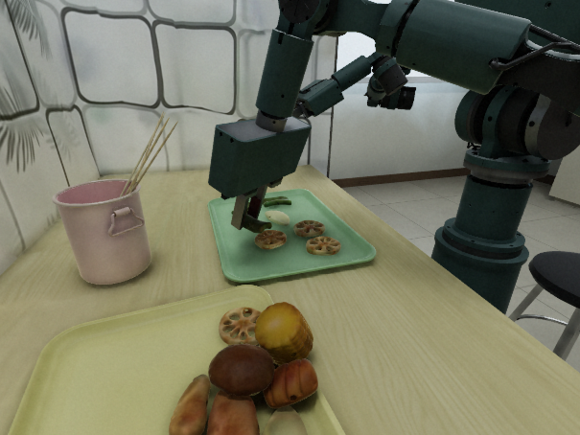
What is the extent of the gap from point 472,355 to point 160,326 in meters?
0.31

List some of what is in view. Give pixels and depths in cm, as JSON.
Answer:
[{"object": "pink bucket", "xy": [104, 255], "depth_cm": 35.7}, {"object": "dark brown oval food", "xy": [251, 368], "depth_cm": 22.9}, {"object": "small elongated food", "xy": [198, 392], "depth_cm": 23.4}]

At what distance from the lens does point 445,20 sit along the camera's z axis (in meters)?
0.27

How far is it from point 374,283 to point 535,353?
164mm

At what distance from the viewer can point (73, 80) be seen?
0.70 metres

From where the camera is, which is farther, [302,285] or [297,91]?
[302,285]

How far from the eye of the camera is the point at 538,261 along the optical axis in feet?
3.25

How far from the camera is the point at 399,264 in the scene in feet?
1.44

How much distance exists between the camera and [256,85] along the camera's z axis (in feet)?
2.65

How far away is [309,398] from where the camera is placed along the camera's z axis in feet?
0.81

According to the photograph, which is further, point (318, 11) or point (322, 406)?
point (318, 11)

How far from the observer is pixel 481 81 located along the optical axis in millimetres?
274

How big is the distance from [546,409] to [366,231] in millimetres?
317

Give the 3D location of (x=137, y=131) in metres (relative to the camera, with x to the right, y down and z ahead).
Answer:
(-0.402, -0.224, 0.785)

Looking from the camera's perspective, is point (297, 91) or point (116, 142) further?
point (116, 142)

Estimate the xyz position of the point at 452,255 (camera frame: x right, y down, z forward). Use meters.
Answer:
(0.307, 0.072, 0.595)

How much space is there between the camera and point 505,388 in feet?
0.88

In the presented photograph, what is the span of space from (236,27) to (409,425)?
2.719 ft
